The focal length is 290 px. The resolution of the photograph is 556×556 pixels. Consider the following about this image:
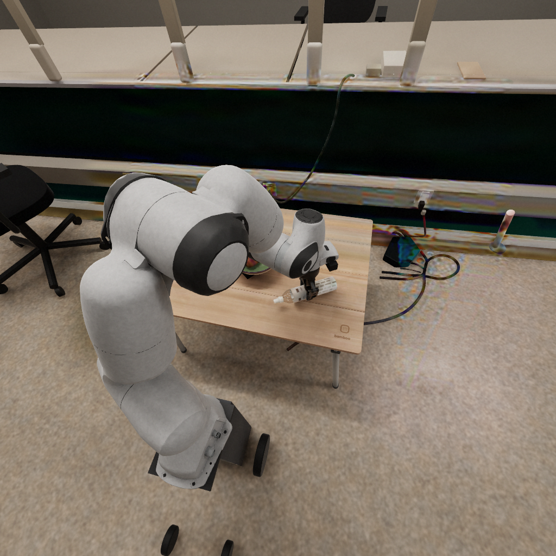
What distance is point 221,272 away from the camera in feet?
1.113

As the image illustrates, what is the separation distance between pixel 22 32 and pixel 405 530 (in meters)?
2.414

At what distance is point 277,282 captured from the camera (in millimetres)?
1080

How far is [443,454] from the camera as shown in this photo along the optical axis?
112.2 cm

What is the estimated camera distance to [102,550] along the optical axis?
1.018 m

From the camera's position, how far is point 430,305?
149.1 centimetres

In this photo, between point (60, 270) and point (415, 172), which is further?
point (60, 270)

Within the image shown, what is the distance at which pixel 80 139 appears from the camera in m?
1.645

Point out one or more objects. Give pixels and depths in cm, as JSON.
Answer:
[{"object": "white patterned container", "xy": [300, 295], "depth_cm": 97.3}]

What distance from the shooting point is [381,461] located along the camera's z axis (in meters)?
1.120

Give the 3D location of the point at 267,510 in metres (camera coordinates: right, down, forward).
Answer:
(-0.036, 0.836, 1.056)

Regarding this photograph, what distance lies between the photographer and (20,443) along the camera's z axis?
4.037 feet

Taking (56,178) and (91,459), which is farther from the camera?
(56,178)

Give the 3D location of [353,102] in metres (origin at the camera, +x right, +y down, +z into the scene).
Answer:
(0.320, -0.747, 1.247)

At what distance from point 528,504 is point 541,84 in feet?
4.969

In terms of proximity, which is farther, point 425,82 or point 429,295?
point 429,295

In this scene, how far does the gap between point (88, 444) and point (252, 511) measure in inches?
28.59

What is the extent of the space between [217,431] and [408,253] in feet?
4.447
